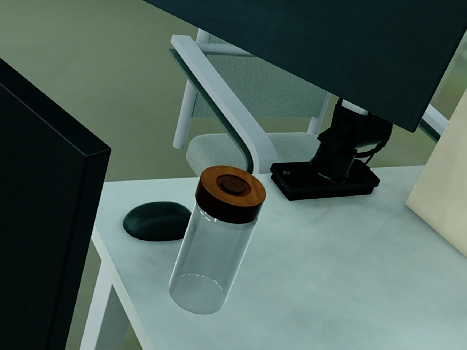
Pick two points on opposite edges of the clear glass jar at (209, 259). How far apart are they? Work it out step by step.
Physical size ≈ 7.5 cm
Opposite edges: (179, 250), (238, 269)
Apparent size = √((238 − 179)² + (269 − 250)²) = 62 px
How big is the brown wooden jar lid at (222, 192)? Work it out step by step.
Physical size ≈ 7.7 cm
Opposite edges: (197, 184), (262, 205)
Apparent size = √((262 − 197)² + (205 − 184)²) = 68 px
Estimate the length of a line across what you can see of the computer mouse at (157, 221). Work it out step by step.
Physical size ≈ 5.9 cm
Opposite edges: (157, 201), (157, 241)
Apparent size = 241 − 201 = 40 px
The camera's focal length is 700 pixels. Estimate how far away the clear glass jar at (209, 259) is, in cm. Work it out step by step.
Depth = focal length × physical size ÷ apparent size = 700 × 7.5 ÷ 62 = 84.7 cm
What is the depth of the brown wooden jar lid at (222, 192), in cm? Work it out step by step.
Depth = focal length × physical size ÷ apparent size = 700 × 7.7 ÷ 68 = 79.3 cm
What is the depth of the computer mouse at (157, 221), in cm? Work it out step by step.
Depth = focal length × physical size ÷ apparent size = 700 × 5.9 ÷ 40 = 103.2 cm
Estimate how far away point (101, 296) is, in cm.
108.2
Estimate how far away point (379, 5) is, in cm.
44.4
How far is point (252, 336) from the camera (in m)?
0.865
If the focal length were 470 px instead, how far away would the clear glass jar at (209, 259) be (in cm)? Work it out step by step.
Depth = focal length × physical size ÷ apparent size = 470 × 7.5 ÷ 62 = 56.9 cm
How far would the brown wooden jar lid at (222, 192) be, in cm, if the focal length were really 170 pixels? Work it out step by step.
Depth = focal length × physical size ÷ apparent size = 170 × 7.7 ÷ 68 = 19.2 cm
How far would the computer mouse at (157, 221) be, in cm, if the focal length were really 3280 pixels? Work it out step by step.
Depth = focal length × physical size ÷ apparent size = 3280 × 5.9 ÷ 40 = 483.8 cm
